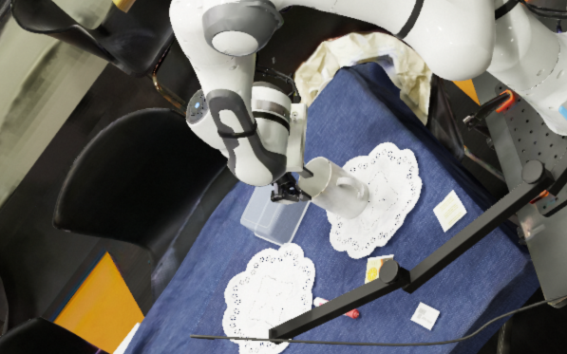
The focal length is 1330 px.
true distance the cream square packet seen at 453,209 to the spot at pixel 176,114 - 1.0 m.
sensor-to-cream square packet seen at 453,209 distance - 2.5 m.
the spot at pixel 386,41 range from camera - 3.1 m.
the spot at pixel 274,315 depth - 2.7 m.
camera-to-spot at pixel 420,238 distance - 2.5 m.
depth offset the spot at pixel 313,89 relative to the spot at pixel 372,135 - 0.5 m.
